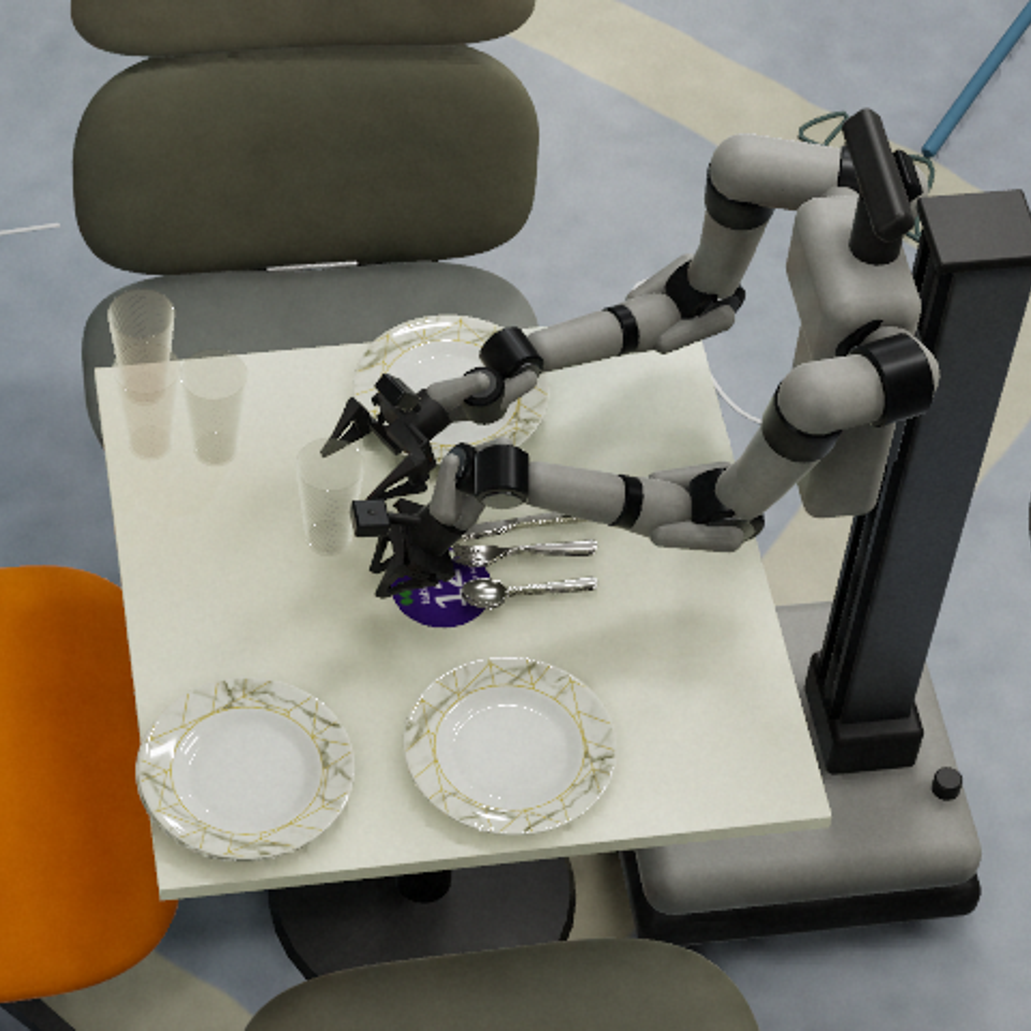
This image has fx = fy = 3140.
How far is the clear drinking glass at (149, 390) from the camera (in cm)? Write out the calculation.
True size ≈ 15.3 cm
Edges: (142, 343), (161, 457)
Apparent size = sqrt((161 - 142)^2 + (457 - 343)^2) = 116 px
Distance = focal length * true size / apparent size = 3140 * 15.3 / 116 = 414.2 cm
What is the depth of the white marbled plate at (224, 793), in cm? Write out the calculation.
True size ≈ 25.4 cm
Edges: (137, 767), (354, 767)
Apparent size = 354 - 137 = 217 px
Distance = focal length * true size / apparent size = 3140 * 25.4 / 217 = 367.5 cm
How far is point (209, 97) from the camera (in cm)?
435.3
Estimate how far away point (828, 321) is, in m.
3.582
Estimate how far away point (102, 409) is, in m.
4.038
